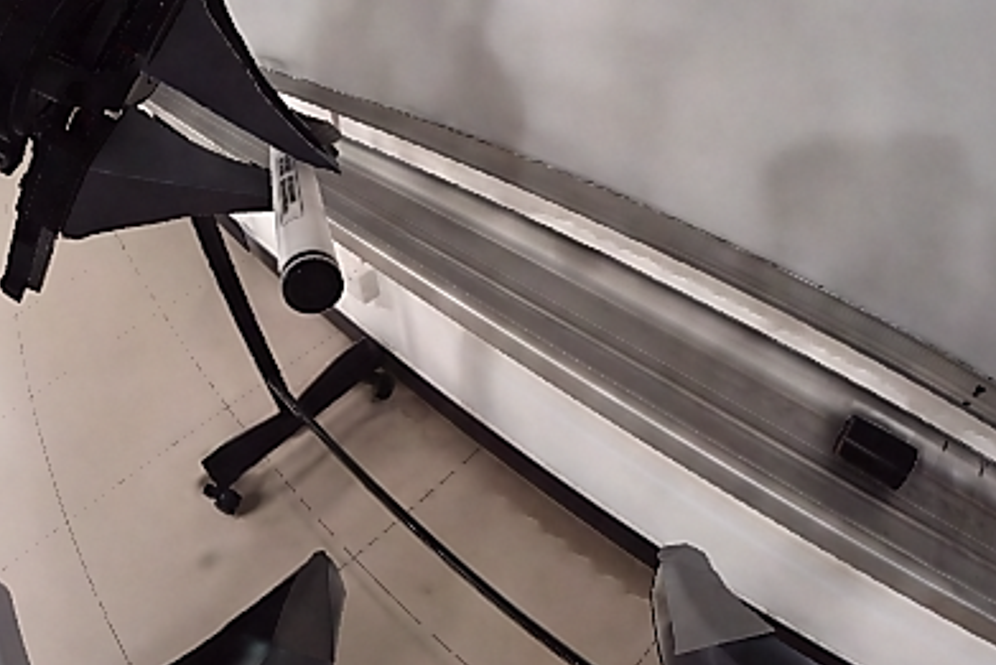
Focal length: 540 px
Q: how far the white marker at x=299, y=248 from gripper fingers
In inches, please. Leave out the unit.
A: 3.4
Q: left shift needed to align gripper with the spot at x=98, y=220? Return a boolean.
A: True
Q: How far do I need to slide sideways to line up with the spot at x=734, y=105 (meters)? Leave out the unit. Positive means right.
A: 0.081
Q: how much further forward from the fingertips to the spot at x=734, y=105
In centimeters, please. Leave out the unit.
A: 11.4
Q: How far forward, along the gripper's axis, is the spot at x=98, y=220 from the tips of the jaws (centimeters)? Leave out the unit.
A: 6.1
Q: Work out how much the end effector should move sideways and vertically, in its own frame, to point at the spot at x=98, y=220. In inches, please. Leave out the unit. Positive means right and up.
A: (-4.6, 2.2)
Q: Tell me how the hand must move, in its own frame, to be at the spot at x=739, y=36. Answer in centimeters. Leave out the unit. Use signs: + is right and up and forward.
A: (7.9, 11.2, 10.2)
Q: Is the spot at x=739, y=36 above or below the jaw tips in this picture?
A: Above
